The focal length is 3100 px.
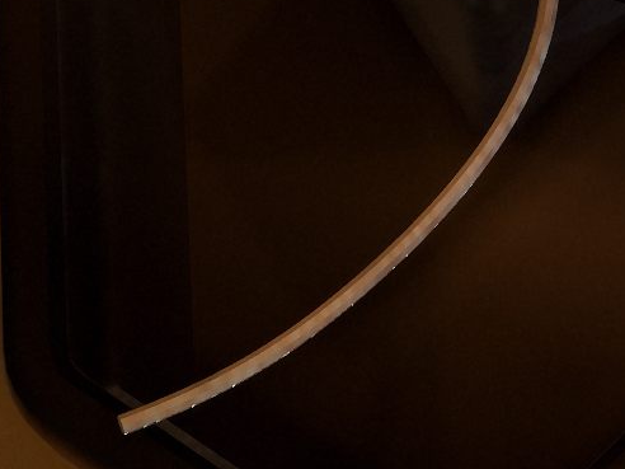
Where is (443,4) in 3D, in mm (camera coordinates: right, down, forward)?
(32, -56, 751)

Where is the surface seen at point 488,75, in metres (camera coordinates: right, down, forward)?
(0.043, -0.039, 0.763)

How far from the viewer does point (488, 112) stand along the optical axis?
31.21 inches

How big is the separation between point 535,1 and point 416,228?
0.325ft

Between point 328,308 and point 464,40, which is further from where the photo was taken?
point 464,40

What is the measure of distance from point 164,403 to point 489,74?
0.537 feet

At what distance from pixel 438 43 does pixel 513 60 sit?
0.039 metres

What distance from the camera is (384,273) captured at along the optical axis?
65.2cm

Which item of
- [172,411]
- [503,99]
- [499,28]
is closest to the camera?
[172,411]

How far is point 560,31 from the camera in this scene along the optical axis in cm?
77.3

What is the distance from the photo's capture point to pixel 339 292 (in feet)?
2.129

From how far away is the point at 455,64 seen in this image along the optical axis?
787mm

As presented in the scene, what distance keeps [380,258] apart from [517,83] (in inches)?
2.08

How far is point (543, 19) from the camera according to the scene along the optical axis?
68.1 cm

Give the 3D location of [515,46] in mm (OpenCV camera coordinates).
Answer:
(49, -45, 750)

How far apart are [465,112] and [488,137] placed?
0.151m

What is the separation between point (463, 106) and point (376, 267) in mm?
171

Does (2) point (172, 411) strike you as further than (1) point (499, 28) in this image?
No

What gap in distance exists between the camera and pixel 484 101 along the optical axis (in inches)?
30.89

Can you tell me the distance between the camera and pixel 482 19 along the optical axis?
2.372 ft

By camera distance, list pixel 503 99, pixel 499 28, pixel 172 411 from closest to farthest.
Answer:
pixel 172 411
pixel 499 28
pixel 503 99

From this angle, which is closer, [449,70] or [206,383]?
[206,383]

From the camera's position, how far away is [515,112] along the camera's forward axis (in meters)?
0.671
